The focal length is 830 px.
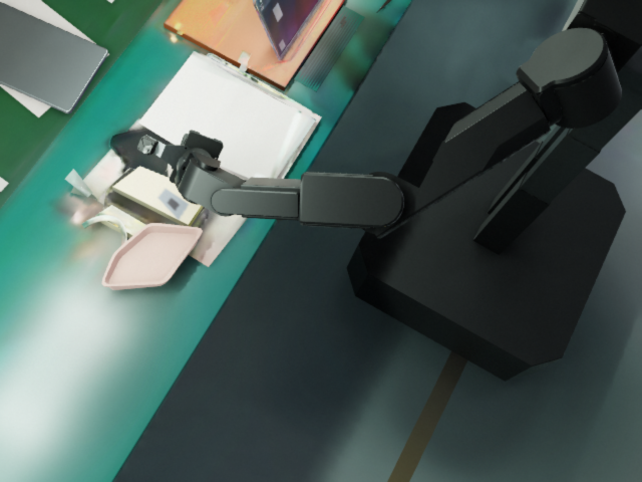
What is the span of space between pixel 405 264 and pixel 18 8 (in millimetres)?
1111

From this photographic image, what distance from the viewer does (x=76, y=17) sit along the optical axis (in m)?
1.753

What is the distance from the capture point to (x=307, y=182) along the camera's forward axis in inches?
51.82

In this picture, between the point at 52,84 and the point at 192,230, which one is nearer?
the point at 192,230

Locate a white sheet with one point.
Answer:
(311, 113)

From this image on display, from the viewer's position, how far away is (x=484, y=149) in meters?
1.293

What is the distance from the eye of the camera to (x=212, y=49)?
5.677 feet

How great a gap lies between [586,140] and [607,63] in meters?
0.407

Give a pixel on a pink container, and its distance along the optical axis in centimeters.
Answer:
(155, 244), 155.0 centimeters

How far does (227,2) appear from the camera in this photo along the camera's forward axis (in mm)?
1772

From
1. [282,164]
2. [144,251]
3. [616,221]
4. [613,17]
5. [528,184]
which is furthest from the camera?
[616,221]

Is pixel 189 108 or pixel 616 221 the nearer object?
pixel 189 108

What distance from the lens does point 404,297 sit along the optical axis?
216.6cm

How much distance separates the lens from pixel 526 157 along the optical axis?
233.4 centimetres

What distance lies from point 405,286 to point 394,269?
2.11 inches

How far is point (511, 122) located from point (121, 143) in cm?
77.4

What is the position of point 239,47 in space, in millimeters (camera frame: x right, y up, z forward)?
(-172, 406, 1737)

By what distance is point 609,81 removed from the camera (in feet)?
4.146

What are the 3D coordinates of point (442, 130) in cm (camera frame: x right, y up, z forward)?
(34.4, 31.3, 233.0)
